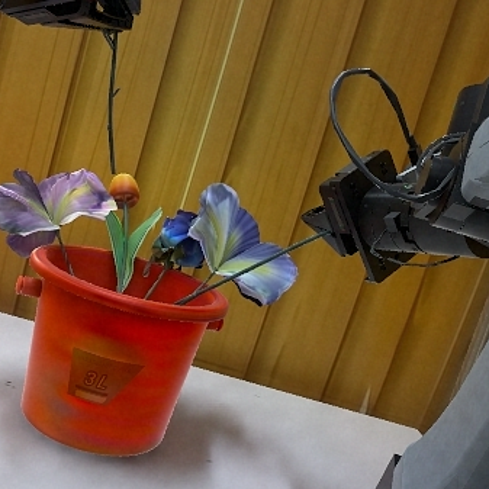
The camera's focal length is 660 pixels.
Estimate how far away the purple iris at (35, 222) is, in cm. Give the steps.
True size ~ 10.5 cm
Edge pixels: (16, 253), (69, 172)
Apparent size = sqrt((69 - 16)**2 + (253 - 172)**2) = 97 px
Depth = focal length * true size / apparent size = 660 * 10.5 / 97 = 71.4 cm
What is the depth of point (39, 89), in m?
0.900
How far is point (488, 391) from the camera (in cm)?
25.9
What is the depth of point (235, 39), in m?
0.883
